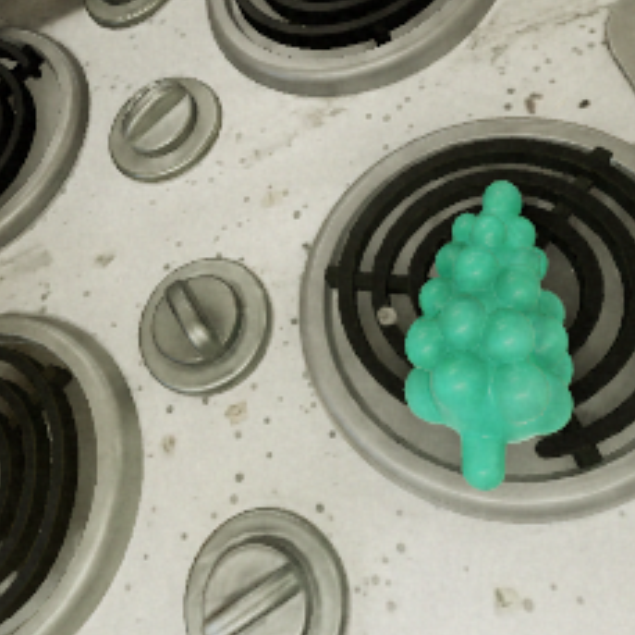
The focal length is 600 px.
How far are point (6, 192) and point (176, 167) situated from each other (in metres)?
0.087

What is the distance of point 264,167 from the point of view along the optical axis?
0.240m

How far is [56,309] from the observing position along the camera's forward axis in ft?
0.806

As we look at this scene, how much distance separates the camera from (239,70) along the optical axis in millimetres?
256

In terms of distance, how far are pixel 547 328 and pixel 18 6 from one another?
0.322 metres

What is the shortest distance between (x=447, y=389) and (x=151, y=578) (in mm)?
127

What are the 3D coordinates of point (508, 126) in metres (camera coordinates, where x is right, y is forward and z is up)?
(0.066, 0.205, 0.067)

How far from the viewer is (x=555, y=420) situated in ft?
0.481

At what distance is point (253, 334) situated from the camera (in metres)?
0.214

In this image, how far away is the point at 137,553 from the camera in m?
0.208

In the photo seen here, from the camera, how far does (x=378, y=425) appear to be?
0.620 ft

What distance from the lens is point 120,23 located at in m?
0.281

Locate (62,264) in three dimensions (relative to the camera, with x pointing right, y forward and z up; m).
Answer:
(-0.110, 0.251, 0.024)
